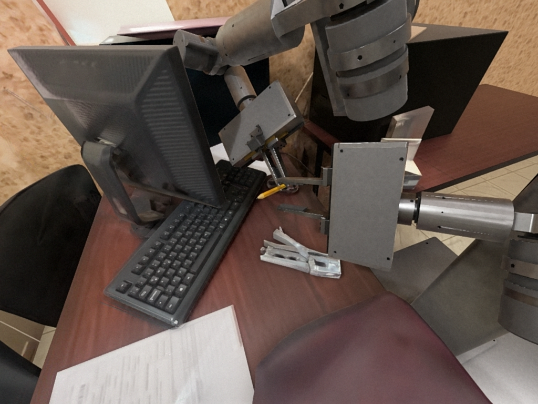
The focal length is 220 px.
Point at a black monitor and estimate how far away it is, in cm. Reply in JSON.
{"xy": [132, 134], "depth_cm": 38.5}
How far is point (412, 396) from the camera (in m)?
0.265
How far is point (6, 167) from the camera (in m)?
0.733
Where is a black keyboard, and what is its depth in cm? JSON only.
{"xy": [174, 257], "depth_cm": 45.6}
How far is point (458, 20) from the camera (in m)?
0.962
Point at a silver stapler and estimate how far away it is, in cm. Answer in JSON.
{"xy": [316, 260], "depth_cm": 45.5}
